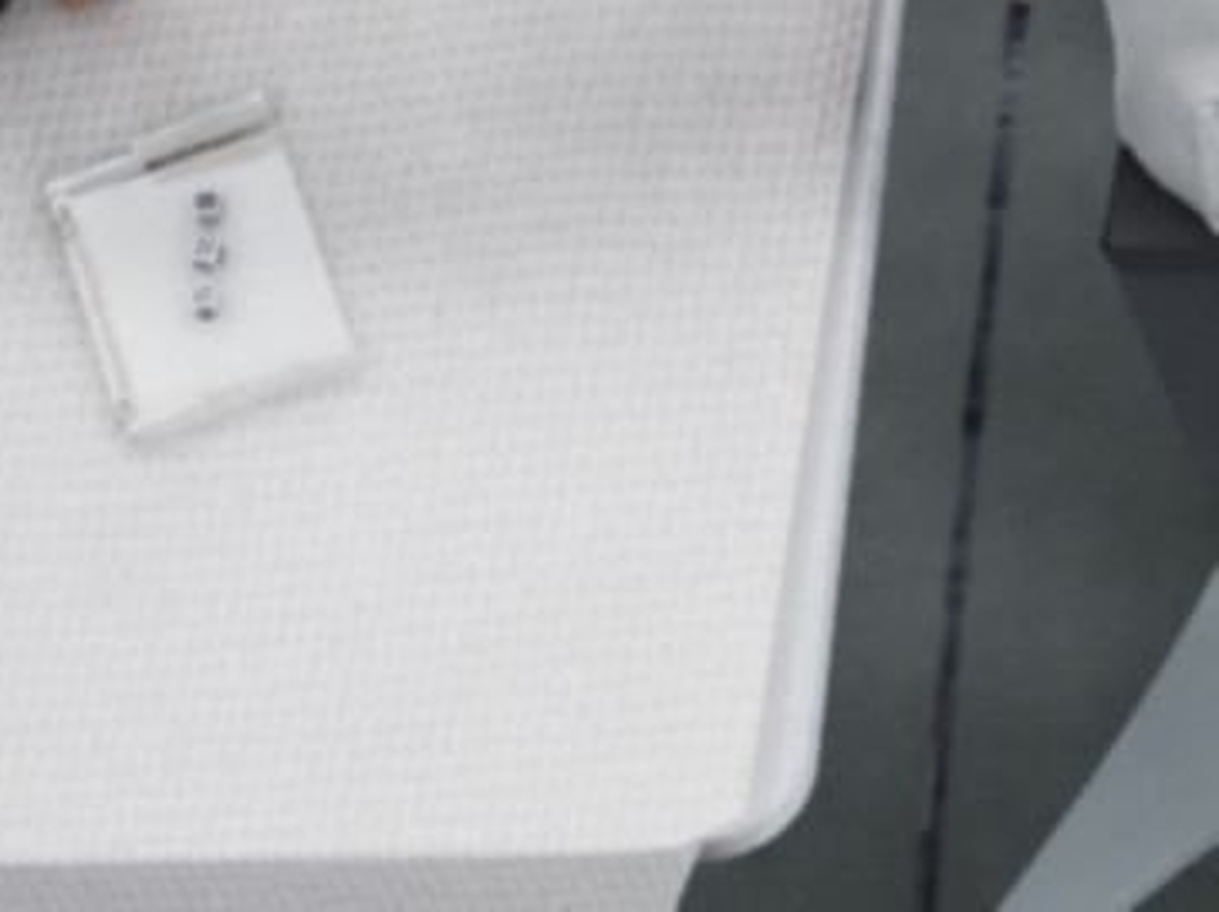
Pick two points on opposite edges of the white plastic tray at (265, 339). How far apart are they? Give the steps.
Actual size ≈ 10.0 cm
Edges: (84, 311), (313, 231)
Apparent size = √((313 − 84)² + (311 − 231)²) = 243 px
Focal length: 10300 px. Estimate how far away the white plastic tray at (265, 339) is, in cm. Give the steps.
Distance = focal length × actual size / apparent size = 10300 × 10.0 / 243 = 423.9 cm
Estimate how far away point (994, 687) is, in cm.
482.0
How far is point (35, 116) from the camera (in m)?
4.315
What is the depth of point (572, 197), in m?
4.201
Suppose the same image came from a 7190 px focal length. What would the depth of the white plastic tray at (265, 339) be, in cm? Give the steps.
Distance = focal length × actual size / apparent size = 7190 × 10.0 / 243 = 295.9 cm
